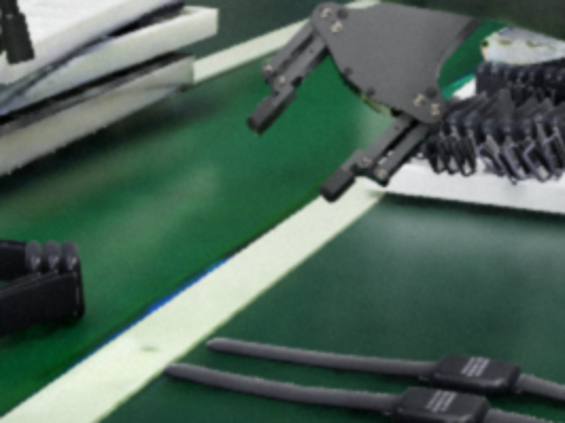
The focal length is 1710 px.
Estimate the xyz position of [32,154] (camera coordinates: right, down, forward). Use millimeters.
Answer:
(-187, -43, 1275)

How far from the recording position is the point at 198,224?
1153 mm

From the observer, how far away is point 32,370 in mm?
858

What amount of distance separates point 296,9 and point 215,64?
502 mm

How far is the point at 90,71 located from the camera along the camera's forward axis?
1328 millimetres

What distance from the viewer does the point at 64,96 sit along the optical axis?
1.406 metres

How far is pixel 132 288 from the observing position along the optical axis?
1.004 m

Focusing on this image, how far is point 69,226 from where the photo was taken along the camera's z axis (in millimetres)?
1133

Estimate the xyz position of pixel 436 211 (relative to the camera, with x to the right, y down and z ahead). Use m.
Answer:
(0.108, 0.000, 1.209)

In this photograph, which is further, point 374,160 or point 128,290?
point 128,290

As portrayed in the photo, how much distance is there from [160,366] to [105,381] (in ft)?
0.118

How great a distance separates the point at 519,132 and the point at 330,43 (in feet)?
1.362

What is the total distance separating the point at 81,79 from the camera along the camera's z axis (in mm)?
1315

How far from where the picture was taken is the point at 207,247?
1.097 m

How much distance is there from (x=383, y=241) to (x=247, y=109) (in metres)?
0.458
